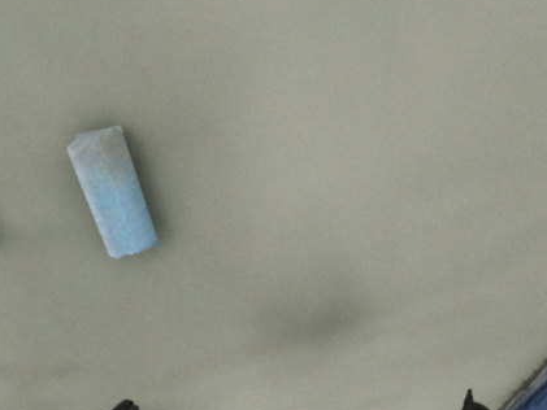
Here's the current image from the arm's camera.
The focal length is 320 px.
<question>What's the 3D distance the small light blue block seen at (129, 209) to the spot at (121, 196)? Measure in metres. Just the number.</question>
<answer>0.006</answer>
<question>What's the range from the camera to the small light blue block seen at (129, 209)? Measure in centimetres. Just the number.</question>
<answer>11.7</answer>
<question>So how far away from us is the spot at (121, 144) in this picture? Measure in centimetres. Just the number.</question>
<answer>11.5</answer>
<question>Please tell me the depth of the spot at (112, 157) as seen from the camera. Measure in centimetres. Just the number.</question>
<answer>11.1</answer>
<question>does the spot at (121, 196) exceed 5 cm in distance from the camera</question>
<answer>yes</answer>
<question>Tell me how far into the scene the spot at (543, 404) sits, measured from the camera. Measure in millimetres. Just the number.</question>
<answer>155</answer>
